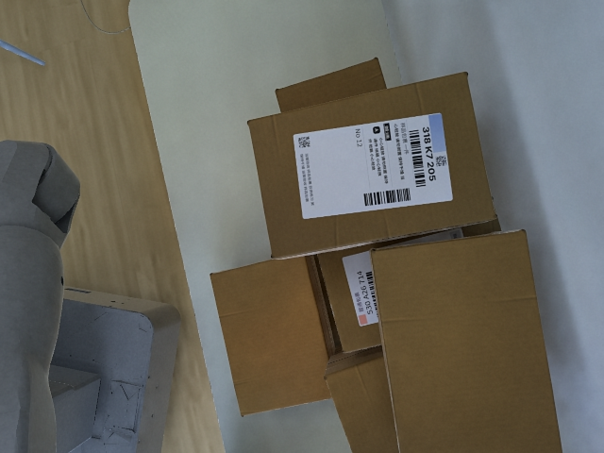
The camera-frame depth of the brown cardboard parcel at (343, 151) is 43 centimeters.
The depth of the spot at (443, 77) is 42 centimeters.
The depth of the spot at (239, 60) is 76 centimeters.
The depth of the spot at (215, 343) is 74 centimeters.
